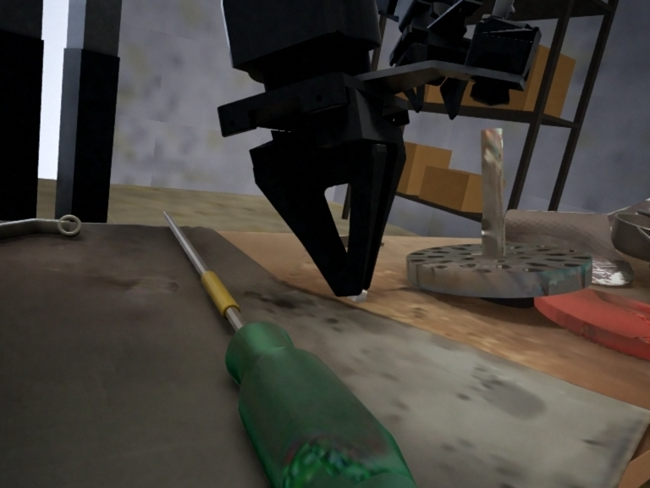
In this image, the depth of the ring spanner at (9,230) is roughly 28.8cm.
The segment joining the grey perforated disc at (433,270) and the green screwdriver at (288,396) has a length of 22.2cm.
The actual distance between the surface at (280,19) and the ring spanner at (9,230) is close to 20.1cm.
From the viewpoint of this photo, the grey perforated disc at (433,270) is 33.8cm away.
The camera sees the green screwdriver at (288,396) at a depth of 13.4cm.
The surface at (136,379) and the surface at (15,432) are 4.2cm apart.
